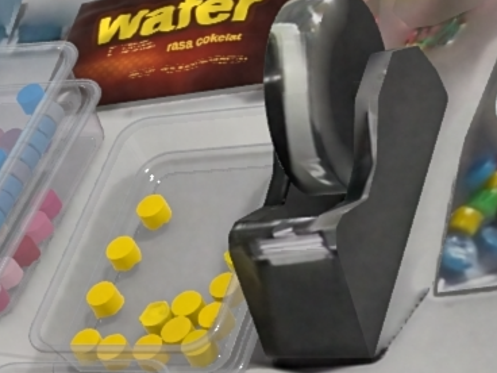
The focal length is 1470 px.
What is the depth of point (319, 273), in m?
0.697
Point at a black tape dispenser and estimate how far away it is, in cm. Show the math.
Location: (324, 220)
Edges: (300, 357), (369, 10)
Size in pixels = √((369 - 300)² + (357 - 10)²) = 354 px
True size ≈ 18.2 cm
Distance = focal length · true size / size in pixels = 1470 · 18.2 / 354 = 75.6 cm
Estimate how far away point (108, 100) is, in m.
0.942
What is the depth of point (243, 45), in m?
0.900
